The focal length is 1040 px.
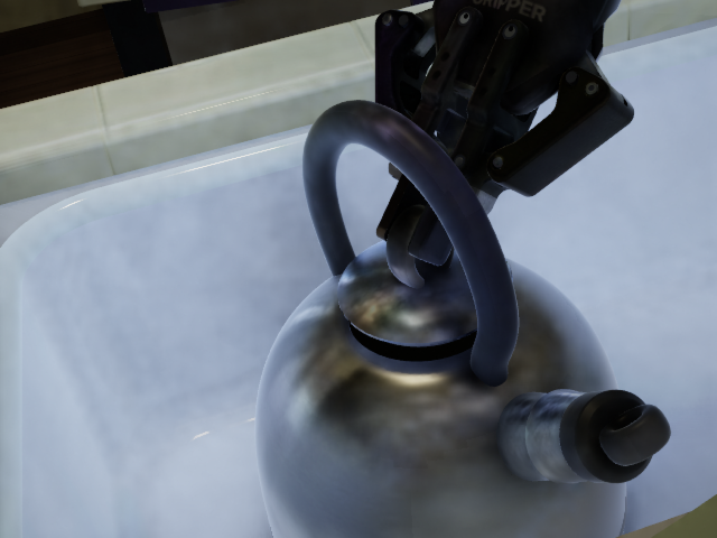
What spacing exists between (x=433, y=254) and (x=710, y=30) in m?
0.28

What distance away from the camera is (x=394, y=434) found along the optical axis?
0.44 metres

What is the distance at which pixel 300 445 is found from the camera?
467mm

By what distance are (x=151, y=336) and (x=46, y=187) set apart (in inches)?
4.11

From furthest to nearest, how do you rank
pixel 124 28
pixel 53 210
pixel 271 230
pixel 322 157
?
pixel 124 28
pixel 271 230
pixel 53 210
pixel 322 157

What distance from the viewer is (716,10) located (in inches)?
24.73

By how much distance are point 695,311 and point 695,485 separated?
0.14 m

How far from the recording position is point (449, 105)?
45.3 cm

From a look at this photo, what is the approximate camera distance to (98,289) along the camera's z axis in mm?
580

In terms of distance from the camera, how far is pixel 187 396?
0.63m

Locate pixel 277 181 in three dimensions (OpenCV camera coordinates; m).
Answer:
(-0.046, -0.049, 0.584)

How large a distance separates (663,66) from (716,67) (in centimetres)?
3.6

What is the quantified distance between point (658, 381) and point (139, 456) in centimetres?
30.9

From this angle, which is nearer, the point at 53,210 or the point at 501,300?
the point at 501,300

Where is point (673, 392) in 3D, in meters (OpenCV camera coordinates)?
(0.184, 0.072, 0.608)

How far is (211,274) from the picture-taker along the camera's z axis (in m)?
0.60

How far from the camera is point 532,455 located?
418 millimetres

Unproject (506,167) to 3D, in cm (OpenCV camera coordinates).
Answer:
(6.0, -4.1, 42.2)

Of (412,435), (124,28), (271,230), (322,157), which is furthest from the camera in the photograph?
(124,28)

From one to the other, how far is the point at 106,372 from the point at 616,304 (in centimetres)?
32.1

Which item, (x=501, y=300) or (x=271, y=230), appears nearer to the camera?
(x=501, y=300)

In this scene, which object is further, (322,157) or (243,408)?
(243,408)

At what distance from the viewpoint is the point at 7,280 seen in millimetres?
516
